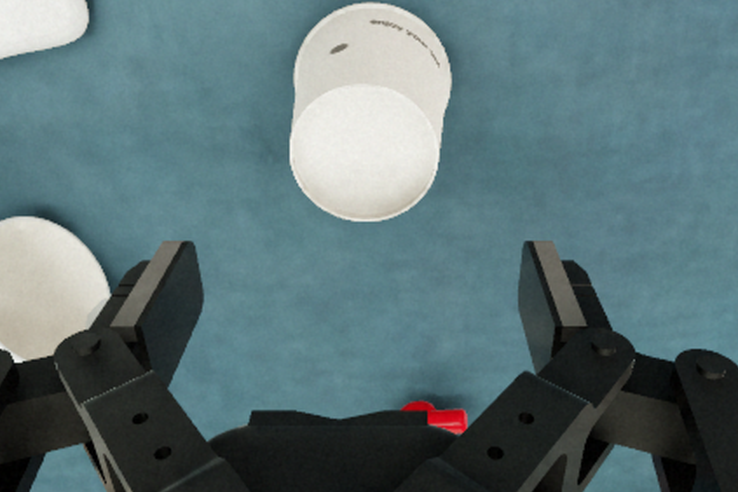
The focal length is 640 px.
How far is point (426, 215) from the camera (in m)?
0.340
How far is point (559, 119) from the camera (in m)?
0.314
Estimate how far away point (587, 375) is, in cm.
11.7
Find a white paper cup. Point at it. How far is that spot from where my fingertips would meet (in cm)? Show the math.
Where the fingertips would meet: pixel (360, 258), depth ≈ 17.4 cm
White paper cup: pixel (339, 159), depth ≈ 23.4 cm
Ahead = object depth − fingertip depth = 23.4 − 17.4 = 6.0 cm
Right of the fingertips ≈ -1.1 cm
Down from the fingertips ≈ -3.2 cm
Straight-line distance = √(ahead² + right² + down²) = √(6.0² + (-1.1)² + (-3.2)²) = 6.9 cm
